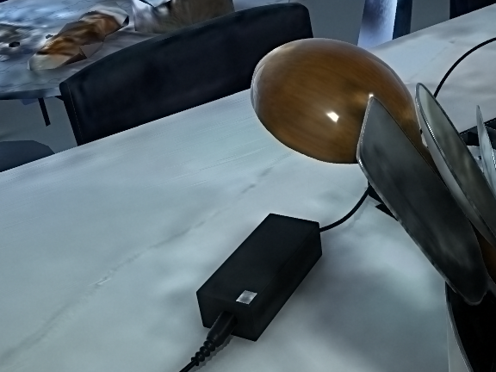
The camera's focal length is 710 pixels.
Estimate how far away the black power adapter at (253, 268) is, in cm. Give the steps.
Real size ≈ 5.4 cm
Endpoints: (232, 252), (290, 296)
Apparent size = √((290 - 232)² + (296 - 252)²) = 73 px
Depth = focal length · real size / apparent size = 710 · 5.4 / 73 = 52.5 cm
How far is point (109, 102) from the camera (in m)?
0.99
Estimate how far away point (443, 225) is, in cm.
27.8
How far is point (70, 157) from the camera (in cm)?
79.5
